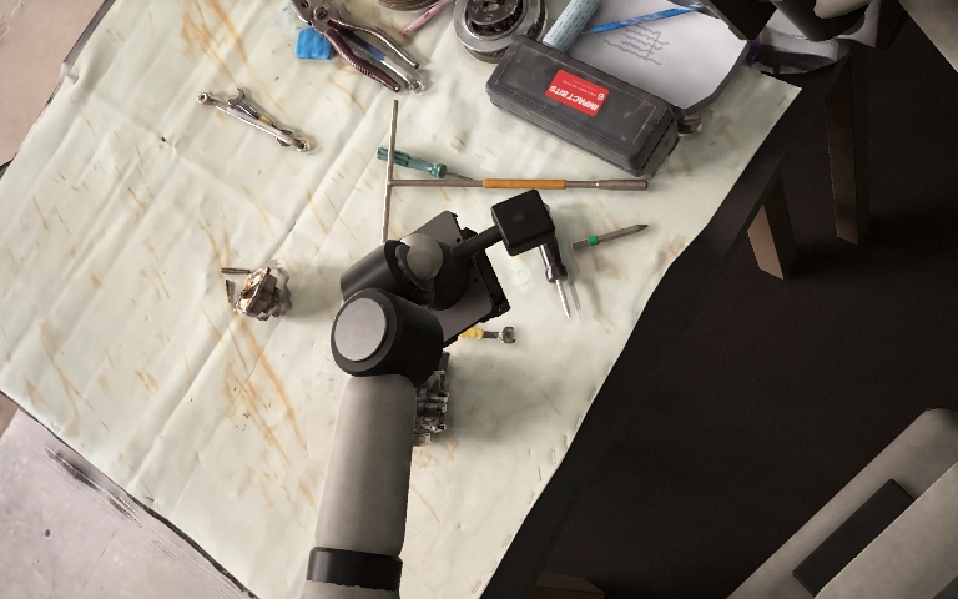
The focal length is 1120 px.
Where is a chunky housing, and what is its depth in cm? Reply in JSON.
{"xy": [247, 305], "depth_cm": 127.6}
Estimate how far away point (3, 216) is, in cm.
148.8
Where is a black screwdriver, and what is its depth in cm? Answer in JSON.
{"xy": [556, 273], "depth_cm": 118.3}
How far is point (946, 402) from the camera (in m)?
1.806
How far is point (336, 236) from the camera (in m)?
1.312
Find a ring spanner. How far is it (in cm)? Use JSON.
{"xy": [392, 65], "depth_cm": 134.0}
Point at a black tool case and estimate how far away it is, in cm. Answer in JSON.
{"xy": [595, 106], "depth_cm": 119.4}
